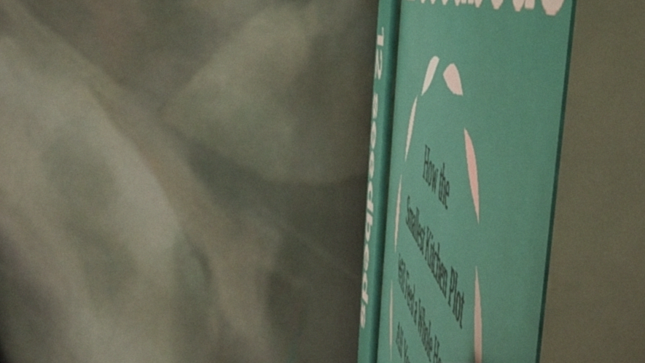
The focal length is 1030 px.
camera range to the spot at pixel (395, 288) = 266 mm
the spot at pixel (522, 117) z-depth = 138 mm
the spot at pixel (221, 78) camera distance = 324 mm
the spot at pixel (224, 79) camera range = 324 mm
